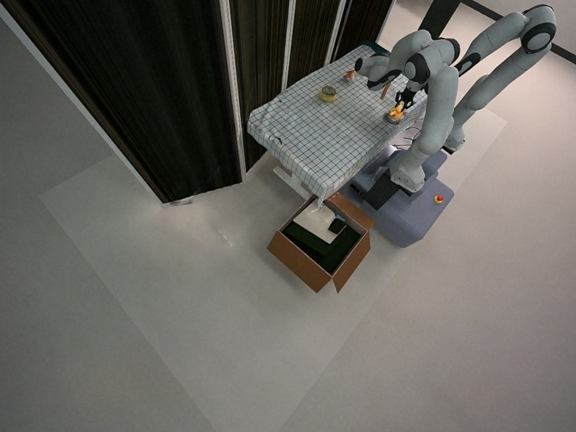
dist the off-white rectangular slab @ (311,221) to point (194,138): 0.87 m
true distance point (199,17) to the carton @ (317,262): 1.32 m
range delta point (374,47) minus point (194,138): 0.58 m
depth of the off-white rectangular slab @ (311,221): 1.53 m
